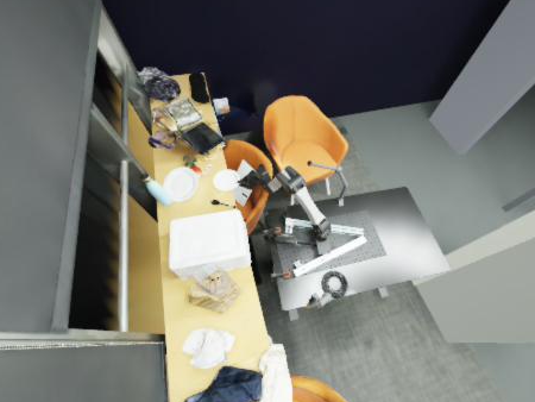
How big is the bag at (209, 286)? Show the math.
True span ≈ 23.8 cm
Opposite edges: (193, 281), (238, 296)
Apparent span = √((238 - 193)² + (296 - 281)²) = 47 px
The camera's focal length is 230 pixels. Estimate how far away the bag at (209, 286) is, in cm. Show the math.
Depth = focal length · true span / apparent span = 230 · 23.8 / 47 = 116.5 cm
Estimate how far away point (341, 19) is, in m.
2.066
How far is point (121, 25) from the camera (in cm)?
165.0
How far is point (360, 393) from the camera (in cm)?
166.3
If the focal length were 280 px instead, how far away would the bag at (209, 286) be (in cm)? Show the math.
Depth = focal length · true span / apparent span = 280 · 23.8 / 47 = 141.8 cm
